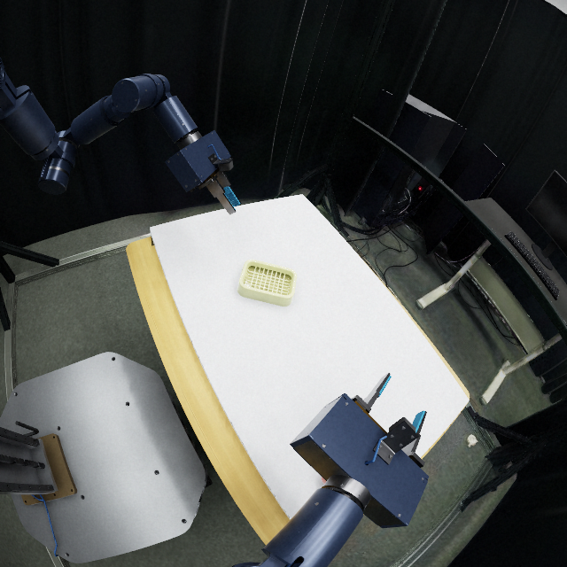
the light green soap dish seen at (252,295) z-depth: 23.4 inches.
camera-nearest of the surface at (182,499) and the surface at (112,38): The surface at (182,499).
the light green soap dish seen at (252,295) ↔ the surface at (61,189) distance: 20.0 inches.
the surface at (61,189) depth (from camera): 18.0 inches.
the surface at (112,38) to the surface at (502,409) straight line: 115.7 inches.
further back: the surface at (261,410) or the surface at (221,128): The surface at (221,128).
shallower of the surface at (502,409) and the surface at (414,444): The surface at (414,444).
